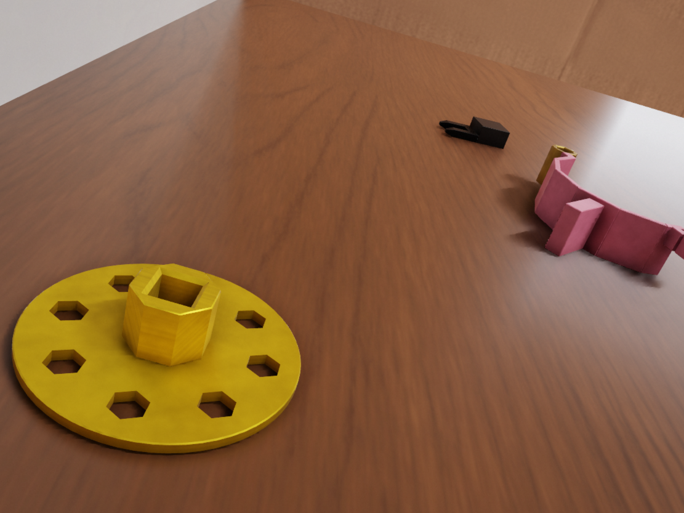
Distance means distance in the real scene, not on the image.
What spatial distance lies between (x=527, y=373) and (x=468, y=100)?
37.7 centimetres

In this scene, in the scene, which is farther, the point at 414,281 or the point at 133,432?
the point at 414,281

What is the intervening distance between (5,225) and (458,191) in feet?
0.695

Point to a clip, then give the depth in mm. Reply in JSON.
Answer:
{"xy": [478, 126], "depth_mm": 417}

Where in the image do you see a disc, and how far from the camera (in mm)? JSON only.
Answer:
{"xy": [165, 319], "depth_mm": 144}

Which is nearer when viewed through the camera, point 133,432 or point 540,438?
point 133,432

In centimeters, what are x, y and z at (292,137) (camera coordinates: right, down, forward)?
(-2.6, -6.2, 32.7)

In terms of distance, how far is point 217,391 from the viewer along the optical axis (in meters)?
0.148

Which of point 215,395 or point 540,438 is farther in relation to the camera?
point 540,438

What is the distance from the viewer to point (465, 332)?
208 mm

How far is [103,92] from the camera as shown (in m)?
0.307

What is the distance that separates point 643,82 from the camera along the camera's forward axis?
2.558ft

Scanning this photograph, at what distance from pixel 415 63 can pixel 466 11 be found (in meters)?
0.187

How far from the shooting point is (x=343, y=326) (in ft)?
0.629

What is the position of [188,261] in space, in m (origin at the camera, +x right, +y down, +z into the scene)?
(-0.048, 0.002, 0.198)

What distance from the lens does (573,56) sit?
769 millimetres

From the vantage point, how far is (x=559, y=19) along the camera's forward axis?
0.749m

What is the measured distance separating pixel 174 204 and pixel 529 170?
245mm

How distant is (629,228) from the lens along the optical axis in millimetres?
289
